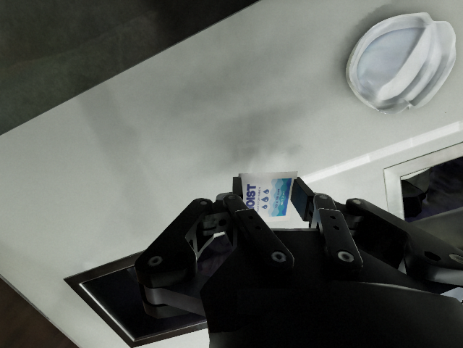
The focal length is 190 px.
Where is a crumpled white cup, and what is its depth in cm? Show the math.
Position in the image: (388, 79)
Opposite edges: (359, 39), (444, 82)
Span in the image = sqrt((444 - 359)^2 + (82 - 39)^2) = 95 px
Actual span: about 9.1 cm
Distance = focal length * actual span / span in the image = 190 * 9.1 / 95 = 18.2 cm
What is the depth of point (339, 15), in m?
0.171
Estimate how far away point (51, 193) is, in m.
0.240
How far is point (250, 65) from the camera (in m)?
0.186
